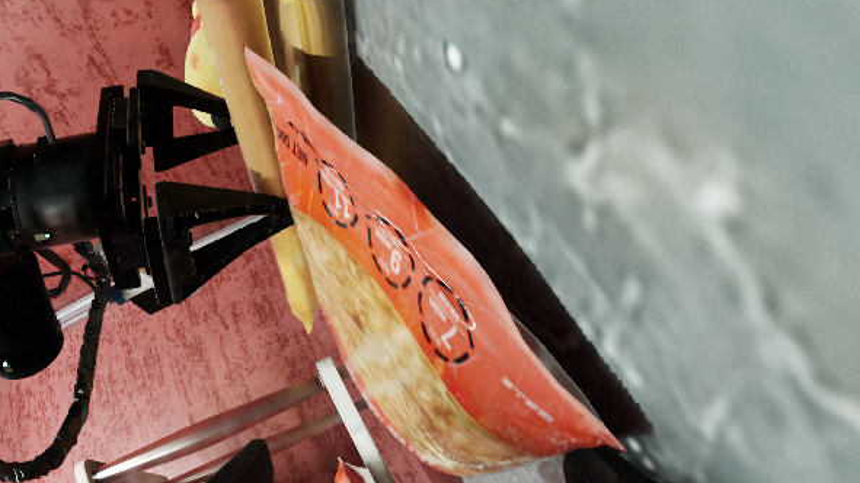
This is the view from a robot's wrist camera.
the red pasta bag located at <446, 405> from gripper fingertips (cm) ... 2
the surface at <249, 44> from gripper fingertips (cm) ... 15
